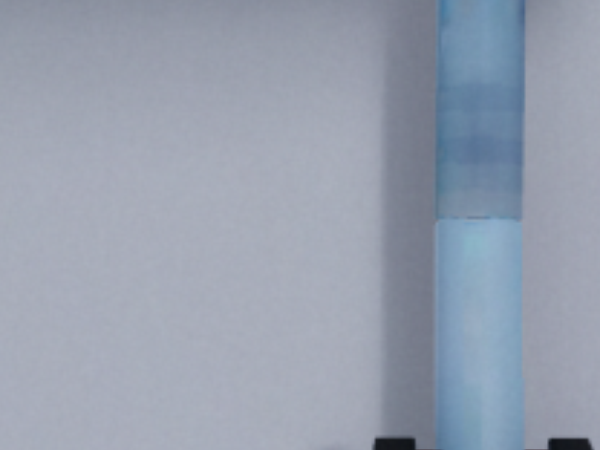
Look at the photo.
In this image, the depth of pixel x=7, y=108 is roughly 8 in.
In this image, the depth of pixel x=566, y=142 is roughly 8 in.
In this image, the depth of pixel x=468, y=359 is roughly 6 in.
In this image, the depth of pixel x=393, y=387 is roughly 7 in.
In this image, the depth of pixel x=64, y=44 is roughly 8 in.
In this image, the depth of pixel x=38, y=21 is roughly 8 in.
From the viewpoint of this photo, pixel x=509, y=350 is 6 in away.
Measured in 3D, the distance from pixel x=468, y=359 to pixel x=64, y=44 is 3 in.
